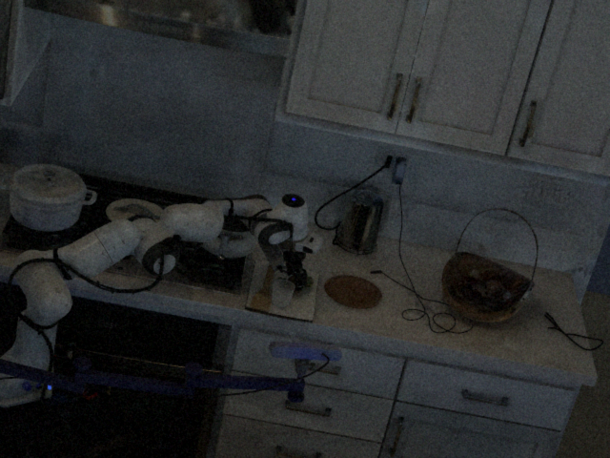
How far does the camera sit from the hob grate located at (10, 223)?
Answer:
about 4.1 m
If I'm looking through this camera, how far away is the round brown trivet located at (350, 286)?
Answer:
about 4.3 m
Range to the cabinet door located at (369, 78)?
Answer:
about 4.0 m
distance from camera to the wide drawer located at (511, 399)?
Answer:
about 4.2 m
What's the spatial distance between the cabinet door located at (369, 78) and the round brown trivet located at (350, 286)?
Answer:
about 0.7 m
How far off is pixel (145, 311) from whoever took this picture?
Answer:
about 4.1 m
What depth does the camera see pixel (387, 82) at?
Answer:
about 4.0 m
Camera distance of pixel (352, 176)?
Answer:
about 4.5 m
